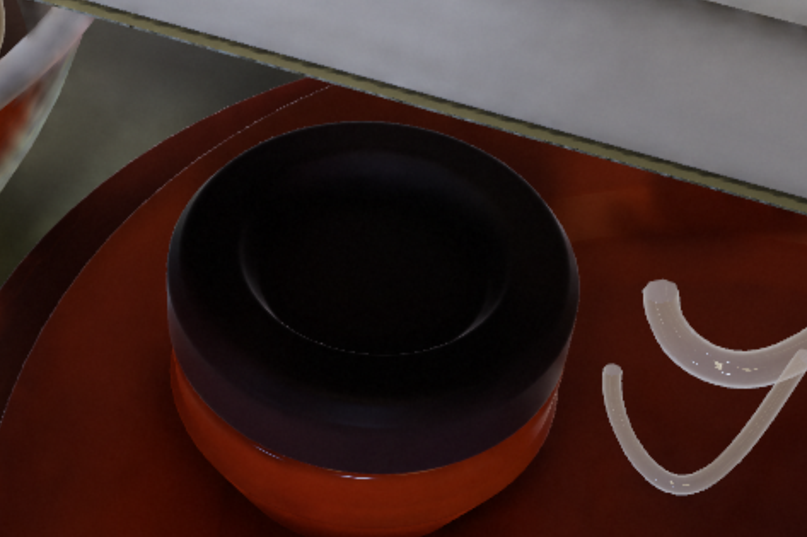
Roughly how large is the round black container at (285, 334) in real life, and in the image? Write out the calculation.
Real size ≈ 6.5 cm
Opposite edges: (167, 297), (579, 297)
Size in the image = 579 - 167 = 412 px
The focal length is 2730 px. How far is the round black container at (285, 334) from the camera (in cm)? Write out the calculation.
Depth = focal length * real size / size in the image = 2730 * 6.5 / 412 = 43.1 cm
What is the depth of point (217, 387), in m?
0.43
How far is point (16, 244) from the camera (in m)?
0.51
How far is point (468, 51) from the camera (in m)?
0.19
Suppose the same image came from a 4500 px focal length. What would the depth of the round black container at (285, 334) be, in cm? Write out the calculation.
Depth = focal length * real size / size in the image = 4500 * 6.5 / 412 = 71.0 cm
